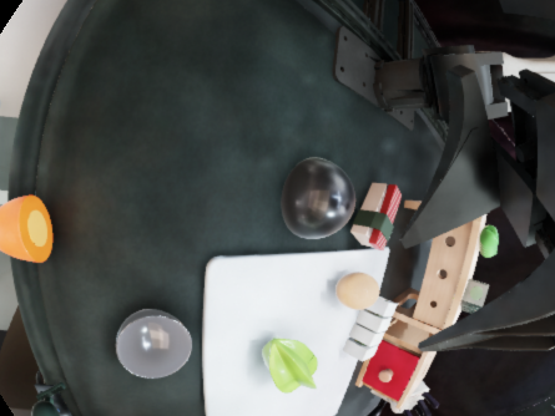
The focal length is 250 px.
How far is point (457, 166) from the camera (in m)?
0.120
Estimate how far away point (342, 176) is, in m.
0.199
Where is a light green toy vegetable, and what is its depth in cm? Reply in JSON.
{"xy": [292, 361], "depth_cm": 17.9}
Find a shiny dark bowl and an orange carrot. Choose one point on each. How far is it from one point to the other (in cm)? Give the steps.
Shiny dark bowl: pixel (326, 208), depth ≈ 18.7 cm
Orange carrot: pixel (35, 217), depth ≈ 6.6 cm
Offset across the image ≈ 14.6 cm
Depth offset = 18.7 - 6.6 = 12.1 cm
Straight-line distance = sqrt(offset across the image^2 + depth offset^2) = sqrt(14.6^2 + 12.1^2) = 19.0 cm
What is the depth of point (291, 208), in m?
0.192
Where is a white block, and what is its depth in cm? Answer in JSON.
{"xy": [374, 325], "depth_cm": 29.7}
